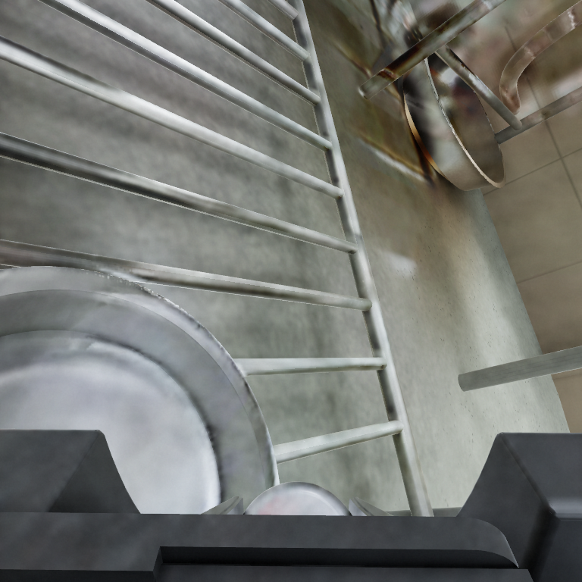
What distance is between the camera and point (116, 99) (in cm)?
39.2

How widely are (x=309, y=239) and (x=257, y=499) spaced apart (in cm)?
42.1

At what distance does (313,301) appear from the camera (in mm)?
504

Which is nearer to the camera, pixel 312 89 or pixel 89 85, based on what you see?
pixel 89 85

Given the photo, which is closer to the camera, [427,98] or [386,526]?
[386,526]

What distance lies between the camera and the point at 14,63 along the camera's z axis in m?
0.339

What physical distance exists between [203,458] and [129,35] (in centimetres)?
37.5

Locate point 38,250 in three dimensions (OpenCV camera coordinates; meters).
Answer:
(-0.161, -0.026, 0.297)

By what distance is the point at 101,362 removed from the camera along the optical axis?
0.302m

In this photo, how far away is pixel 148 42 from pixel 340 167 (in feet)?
0.972

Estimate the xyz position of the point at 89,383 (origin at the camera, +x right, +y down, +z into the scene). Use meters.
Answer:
(-0.126, 0.058, 0.291)

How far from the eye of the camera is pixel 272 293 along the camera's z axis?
0.456m

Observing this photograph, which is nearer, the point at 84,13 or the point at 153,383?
the point at 153,383

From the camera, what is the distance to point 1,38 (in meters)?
0.327

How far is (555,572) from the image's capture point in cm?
4.4

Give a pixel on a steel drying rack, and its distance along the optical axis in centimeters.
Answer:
(216, 208), 43.6 centimeters

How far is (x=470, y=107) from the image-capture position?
1.410 m

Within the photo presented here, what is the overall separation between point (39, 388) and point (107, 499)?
252 millimetres
